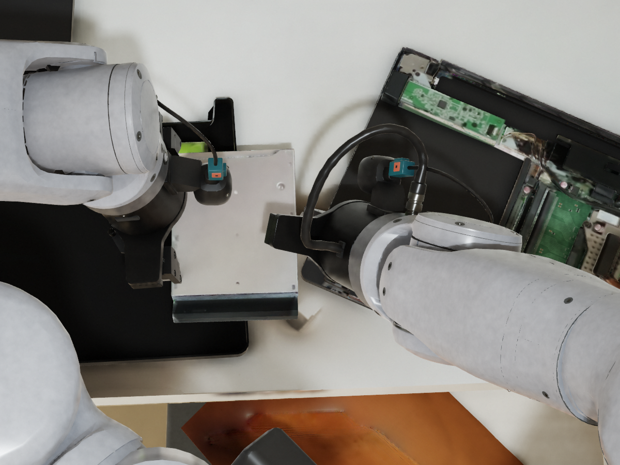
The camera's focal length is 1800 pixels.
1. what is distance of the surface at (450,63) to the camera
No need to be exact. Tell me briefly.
Approximately 1.6 m.
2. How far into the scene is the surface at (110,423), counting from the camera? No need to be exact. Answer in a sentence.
Its depth is about 1.0 m.
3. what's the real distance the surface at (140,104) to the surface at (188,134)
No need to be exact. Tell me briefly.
Looks like 0.4 m.
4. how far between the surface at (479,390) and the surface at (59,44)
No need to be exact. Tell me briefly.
approx 0.6 m
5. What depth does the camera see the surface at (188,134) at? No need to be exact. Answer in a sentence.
That's 1.6 m.
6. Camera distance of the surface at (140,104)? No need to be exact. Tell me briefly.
Estimated at 1.2 m.
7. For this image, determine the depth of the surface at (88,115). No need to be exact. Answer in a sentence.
It's roughly 1.2 m from the lens.
